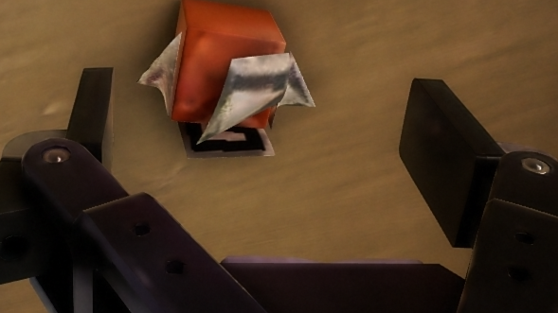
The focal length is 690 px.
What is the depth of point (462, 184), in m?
0.135
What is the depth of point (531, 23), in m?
0.221
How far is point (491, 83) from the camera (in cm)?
22.9
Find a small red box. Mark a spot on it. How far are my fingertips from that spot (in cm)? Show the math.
Where the fingertips would meet: at (255, 93), depth ≈ 17.2 cm
Small red box: at (234, 47), depth ≈ 18.8 cm
Ahead = object depth − fingertip depth = 18.8 − 17.2 = 1.6 cm
Right of the fingertips ≈ -0.4 cm
Down from the fingertips ≈ -1.2 cm
Distance = √(ahead² + right² + down²) = √(1.6² + (-0.4)² + (-1.2)²) = 2.0 cm
